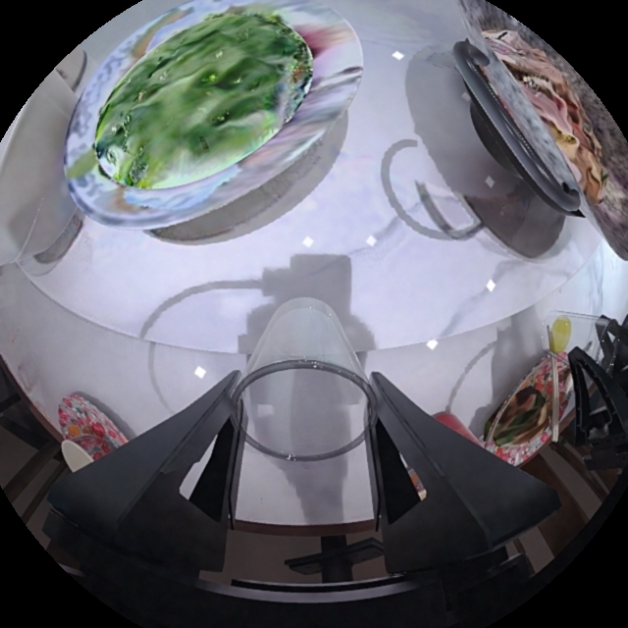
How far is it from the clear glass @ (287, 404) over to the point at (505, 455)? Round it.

40 centimetres

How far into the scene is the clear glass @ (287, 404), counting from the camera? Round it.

12 centimetres

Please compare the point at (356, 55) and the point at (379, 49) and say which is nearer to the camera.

the point at (356, 55)

